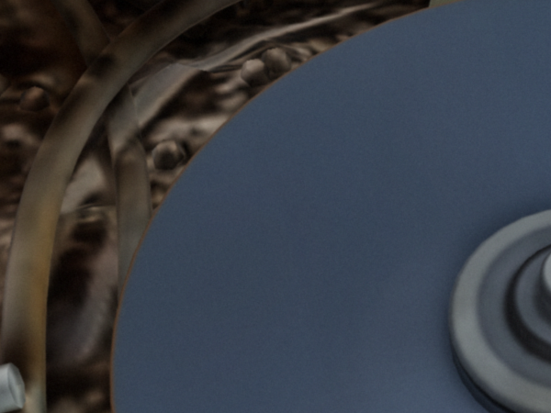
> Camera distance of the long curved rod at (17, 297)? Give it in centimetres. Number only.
40.4
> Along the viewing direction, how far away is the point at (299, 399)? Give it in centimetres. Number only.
30.2
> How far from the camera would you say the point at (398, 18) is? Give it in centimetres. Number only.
34.0
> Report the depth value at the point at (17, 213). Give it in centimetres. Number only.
42.1
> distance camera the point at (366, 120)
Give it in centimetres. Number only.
32.9
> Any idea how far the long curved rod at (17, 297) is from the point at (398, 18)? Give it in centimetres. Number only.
9.8
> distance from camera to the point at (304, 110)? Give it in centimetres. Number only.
33.1
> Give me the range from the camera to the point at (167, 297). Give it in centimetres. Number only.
31.4
